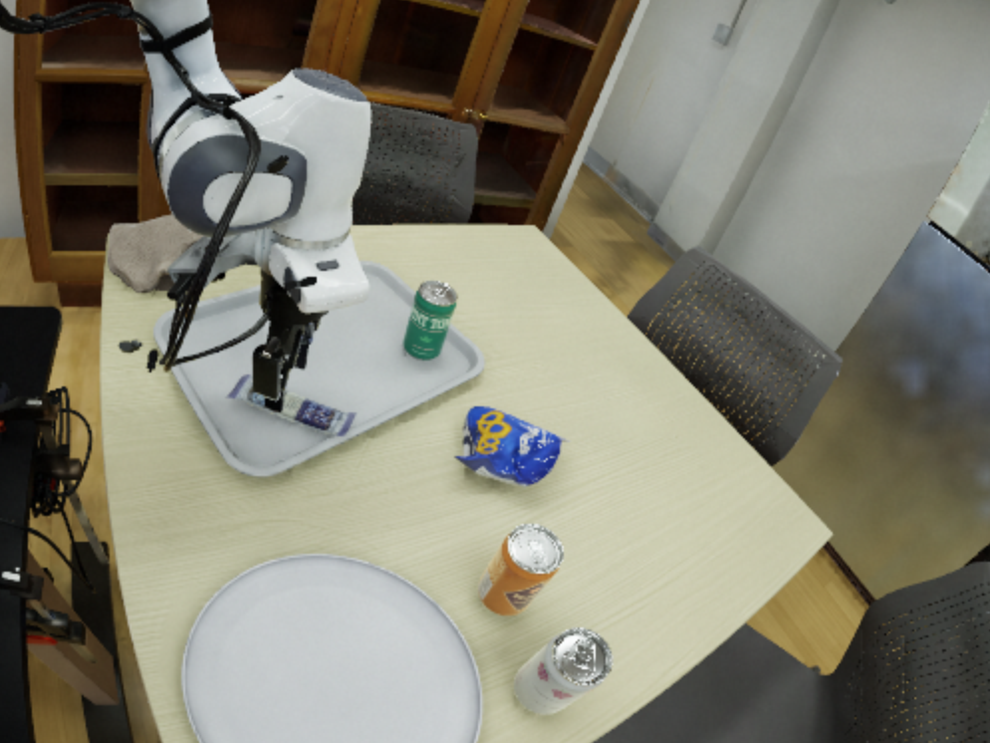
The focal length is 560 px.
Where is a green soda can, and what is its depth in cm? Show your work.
Location: (435, 315)
Edge pixels: (417, 360), (441, 282)
Size in the image = sqrt((441 - 417)^2 + (360 - 282)^2) = 82 px
Physical size: about 11.4 cm
Distance = focal length * physical size / size in the image = 560 * 11.4 / 82 = 77.9 cm
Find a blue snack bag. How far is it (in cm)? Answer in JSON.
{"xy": [493, 457], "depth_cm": 61.4}
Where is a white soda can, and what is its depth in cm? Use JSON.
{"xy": [580, 660], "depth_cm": 38.6}
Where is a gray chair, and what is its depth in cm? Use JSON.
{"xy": [654, 299], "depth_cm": 119.2}
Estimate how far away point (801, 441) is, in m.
1.74
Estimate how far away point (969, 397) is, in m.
1.26
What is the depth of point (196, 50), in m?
0.37
